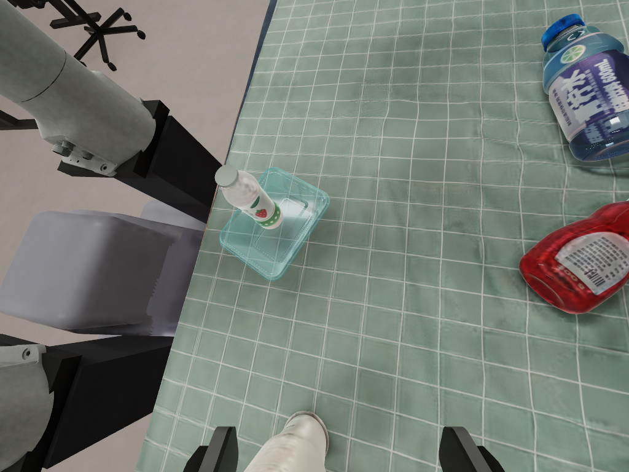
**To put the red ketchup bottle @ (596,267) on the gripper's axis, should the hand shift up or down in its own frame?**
Go up.

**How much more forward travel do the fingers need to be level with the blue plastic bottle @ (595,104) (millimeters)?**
Around 224 mm to go.

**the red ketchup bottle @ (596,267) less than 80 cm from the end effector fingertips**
Yep

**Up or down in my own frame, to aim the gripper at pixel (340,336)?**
It's down.

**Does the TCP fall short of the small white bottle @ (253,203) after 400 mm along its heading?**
Nope

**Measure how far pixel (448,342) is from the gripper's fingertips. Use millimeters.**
Around 245 mm to pixel (448,342).

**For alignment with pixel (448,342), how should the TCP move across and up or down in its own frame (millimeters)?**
The gripper should go 157 mm to the right and 94 mm down.

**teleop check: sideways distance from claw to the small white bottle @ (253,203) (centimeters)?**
Should be 7.3 cm to the left.

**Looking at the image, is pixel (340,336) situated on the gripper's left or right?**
Right, no doubt.

